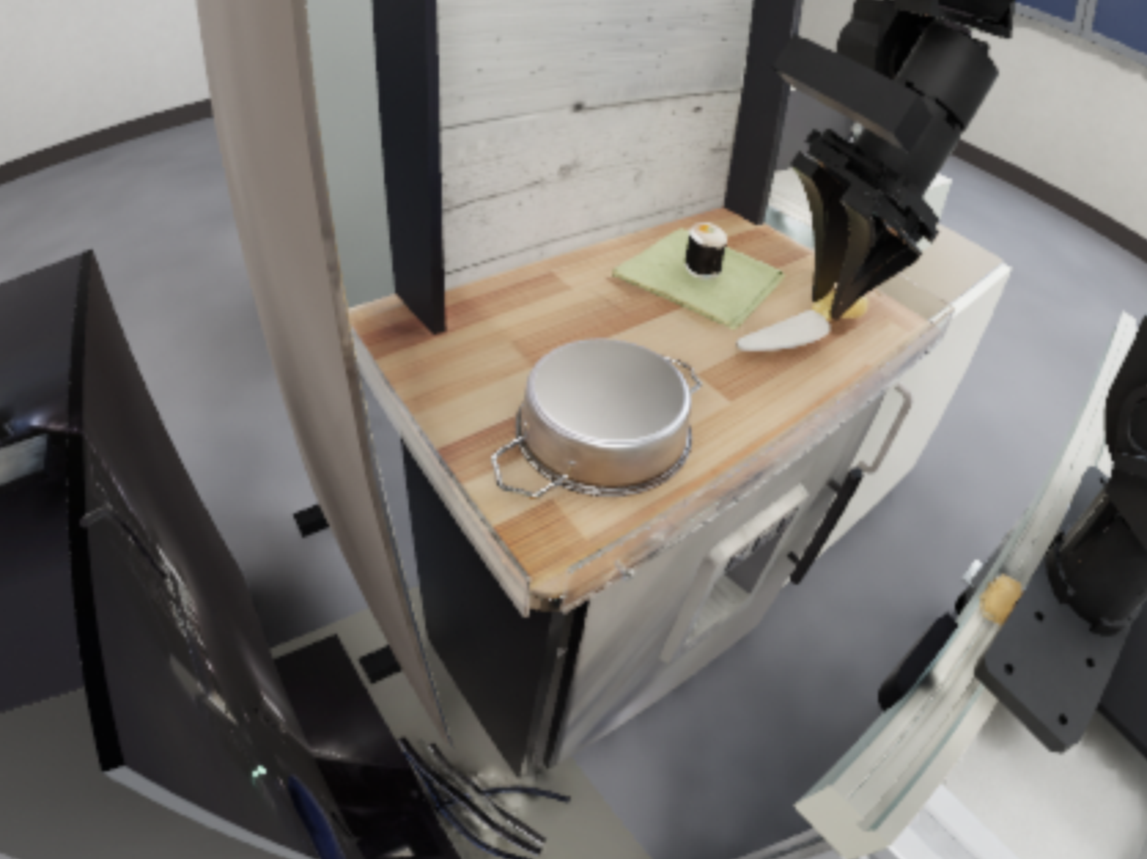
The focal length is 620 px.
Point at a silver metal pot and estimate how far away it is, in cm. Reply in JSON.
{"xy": [591, 418], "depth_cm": 30.2}
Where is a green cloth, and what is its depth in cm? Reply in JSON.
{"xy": [742, 281], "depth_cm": 45.9}
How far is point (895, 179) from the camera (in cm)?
30.3
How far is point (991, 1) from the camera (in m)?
0.27
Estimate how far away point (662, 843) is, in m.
0.52
